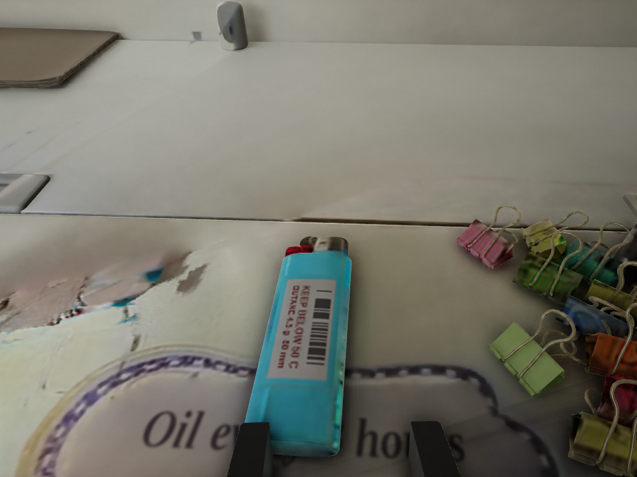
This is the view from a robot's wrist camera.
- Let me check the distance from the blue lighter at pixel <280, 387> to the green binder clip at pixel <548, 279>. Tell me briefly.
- Just about 10.3 centimeters.
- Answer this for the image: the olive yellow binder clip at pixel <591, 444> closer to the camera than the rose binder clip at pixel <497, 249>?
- yes
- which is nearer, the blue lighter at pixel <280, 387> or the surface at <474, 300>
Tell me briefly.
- Should be the blue lighter at pixel <280, 387>.
